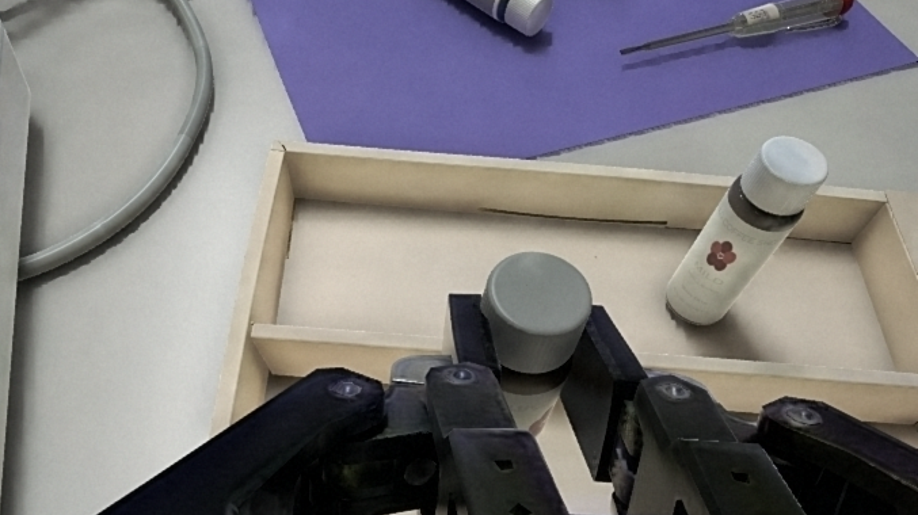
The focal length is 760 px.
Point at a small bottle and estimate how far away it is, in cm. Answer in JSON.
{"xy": [784, 197], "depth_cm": 23.2}
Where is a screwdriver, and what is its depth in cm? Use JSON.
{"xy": [831, 7], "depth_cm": 39.6}
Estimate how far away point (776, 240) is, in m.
0.248
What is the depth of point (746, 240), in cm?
25.0
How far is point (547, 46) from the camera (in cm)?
38.1
